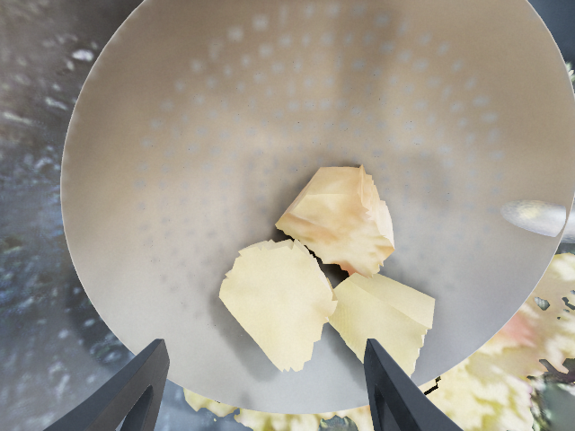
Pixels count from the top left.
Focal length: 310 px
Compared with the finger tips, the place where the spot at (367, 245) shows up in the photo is higher.
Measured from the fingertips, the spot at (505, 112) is 18 centimeters away.
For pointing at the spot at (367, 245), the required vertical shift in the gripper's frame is down.
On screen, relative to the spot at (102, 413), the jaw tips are higher.
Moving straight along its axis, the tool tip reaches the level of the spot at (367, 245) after 10 centimeters.
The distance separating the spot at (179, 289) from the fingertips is 11 centimeters.
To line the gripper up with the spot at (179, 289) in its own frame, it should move 7 centimeters to the left and 4 centimeters down.
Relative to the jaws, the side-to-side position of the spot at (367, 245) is 6 centimeters to the right.
